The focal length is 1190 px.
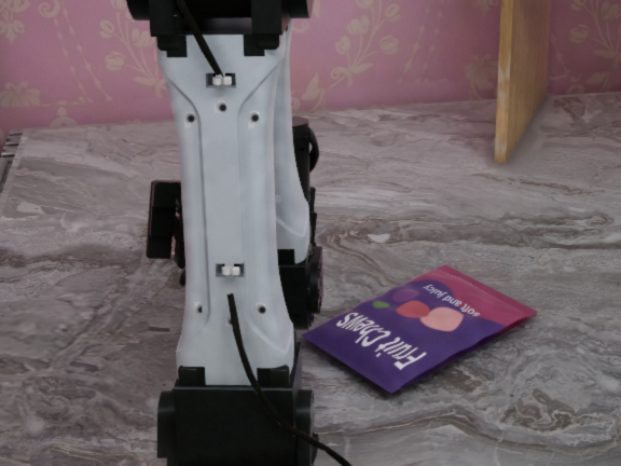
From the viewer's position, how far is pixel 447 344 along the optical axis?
0.924m

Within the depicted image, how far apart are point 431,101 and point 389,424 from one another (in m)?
0.647

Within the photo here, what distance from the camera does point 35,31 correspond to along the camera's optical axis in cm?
136.1

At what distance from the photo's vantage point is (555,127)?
1.322 meters

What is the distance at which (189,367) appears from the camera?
2.142 feet

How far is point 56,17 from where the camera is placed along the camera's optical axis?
4.444ft

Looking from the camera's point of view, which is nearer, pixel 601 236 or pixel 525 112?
pixel 601 236

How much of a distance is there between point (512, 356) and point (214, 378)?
0.356 m

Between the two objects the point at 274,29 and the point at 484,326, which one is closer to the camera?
the point at 274,29

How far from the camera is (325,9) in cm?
137.1

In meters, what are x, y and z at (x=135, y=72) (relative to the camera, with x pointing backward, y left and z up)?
(-1.393, 0.206, 0.188)

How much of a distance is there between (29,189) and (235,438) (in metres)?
0.645

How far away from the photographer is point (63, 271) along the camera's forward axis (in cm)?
108.2

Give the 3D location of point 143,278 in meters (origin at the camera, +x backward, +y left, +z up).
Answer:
(-1.065, 0.149, -0.041)

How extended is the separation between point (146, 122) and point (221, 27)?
0.779 meters

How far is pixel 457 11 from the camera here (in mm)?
1383

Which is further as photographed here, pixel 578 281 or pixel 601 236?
pixel 601 236
